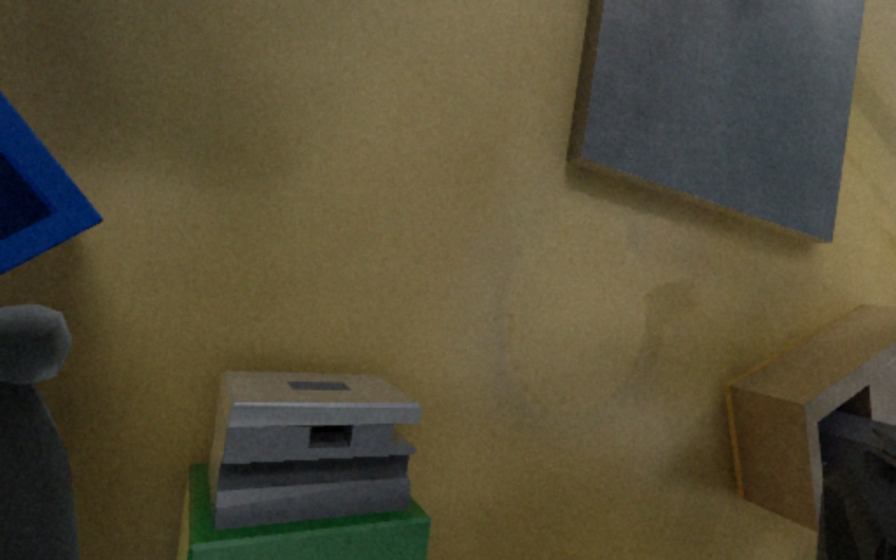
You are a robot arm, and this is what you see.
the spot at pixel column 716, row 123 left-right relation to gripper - right
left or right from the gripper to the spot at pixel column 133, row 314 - left
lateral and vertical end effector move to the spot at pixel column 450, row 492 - left 0.000 metres, then down 0.072 metres
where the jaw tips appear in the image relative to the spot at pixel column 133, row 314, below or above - below
